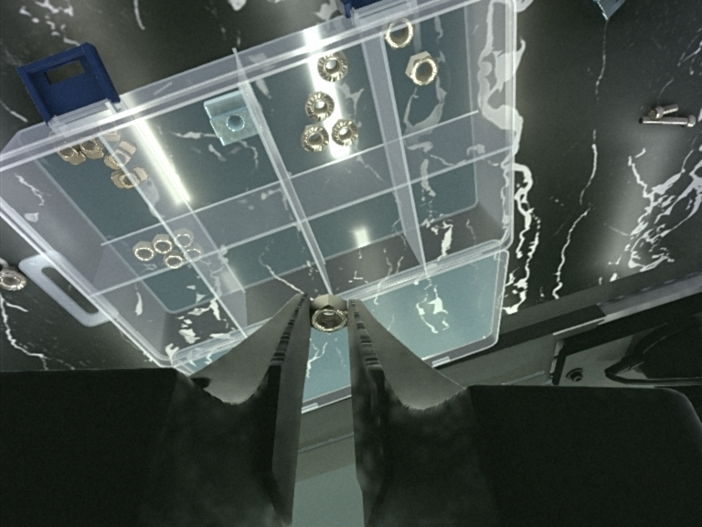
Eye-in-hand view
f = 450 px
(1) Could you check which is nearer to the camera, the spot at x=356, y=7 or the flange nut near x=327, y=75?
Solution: The spot at x=356, y=7.
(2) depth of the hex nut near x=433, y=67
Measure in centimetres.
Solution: 19.8 centimetres.
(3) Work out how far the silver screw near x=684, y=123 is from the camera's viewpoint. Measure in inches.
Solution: 10.1 inches.
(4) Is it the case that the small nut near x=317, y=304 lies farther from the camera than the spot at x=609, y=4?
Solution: Nope.
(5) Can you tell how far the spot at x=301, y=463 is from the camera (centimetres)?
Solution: 42.9 centimetres.
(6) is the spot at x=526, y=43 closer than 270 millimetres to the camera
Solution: Yep.
